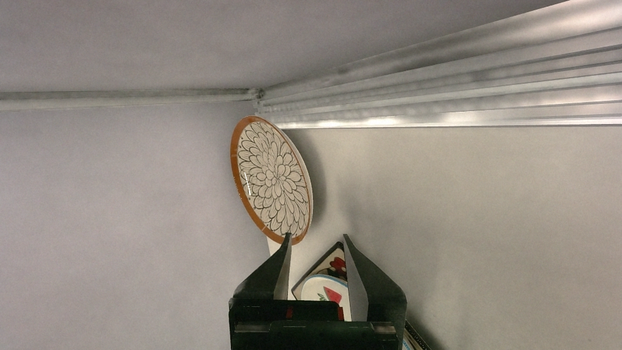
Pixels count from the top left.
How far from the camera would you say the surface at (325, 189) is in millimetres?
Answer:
278
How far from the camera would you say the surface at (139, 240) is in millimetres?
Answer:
340
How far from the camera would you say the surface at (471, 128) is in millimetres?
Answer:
151
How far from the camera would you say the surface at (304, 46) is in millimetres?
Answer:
174
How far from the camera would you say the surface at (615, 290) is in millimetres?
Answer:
125
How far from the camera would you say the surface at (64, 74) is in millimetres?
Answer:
178
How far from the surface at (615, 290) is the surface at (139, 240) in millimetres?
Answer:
513
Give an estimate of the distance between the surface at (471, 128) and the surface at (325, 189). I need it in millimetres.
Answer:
169
